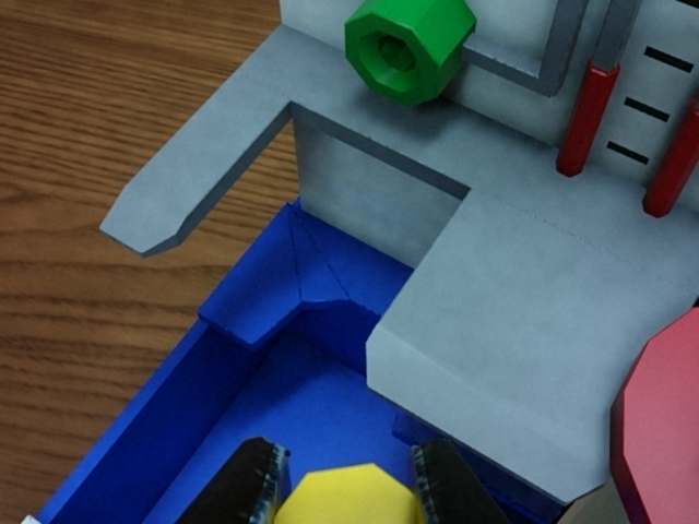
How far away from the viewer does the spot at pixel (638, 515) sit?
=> 12 centimetres
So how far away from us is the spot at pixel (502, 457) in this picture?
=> 14 centimetres
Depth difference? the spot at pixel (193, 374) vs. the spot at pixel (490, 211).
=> 8 centimetres
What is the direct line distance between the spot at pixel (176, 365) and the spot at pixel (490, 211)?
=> 11 centimetres
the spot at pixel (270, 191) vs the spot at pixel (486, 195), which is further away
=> the spot at pixel (270, 191)
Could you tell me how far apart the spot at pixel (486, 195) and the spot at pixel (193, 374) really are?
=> 11 centimetres
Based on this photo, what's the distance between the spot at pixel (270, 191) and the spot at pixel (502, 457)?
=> 21 centimetres
